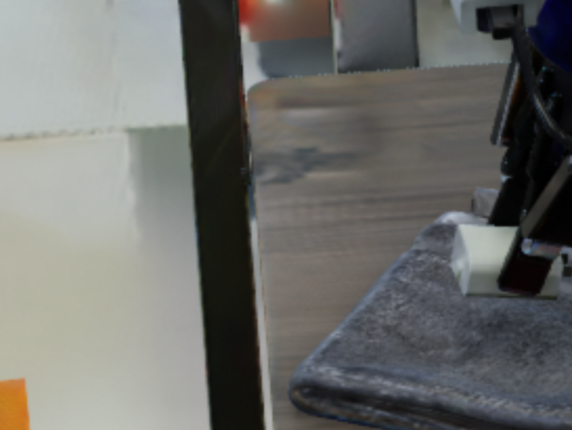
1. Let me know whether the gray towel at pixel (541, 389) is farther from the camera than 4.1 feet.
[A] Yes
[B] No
[A]
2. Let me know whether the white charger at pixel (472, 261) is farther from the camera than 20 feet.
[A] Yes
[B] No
[B]
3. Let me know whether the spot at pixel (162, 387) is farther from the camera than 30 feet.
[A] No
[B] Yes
[A]
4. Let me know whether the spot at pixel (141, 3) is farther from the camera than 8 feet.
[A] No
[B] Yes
[B]
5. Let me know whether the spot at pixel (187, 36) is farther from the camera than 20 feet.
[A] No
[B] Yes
[A]
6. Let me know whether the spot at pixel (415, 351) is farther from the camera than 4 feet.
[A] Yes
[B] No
[A]
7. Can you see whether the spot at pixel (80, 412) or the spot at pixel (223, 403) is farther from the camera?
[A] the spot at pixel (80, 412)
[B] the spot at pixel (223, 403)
[A]
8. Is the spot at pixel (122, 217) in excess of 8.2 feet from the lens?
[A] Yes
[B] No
[A]
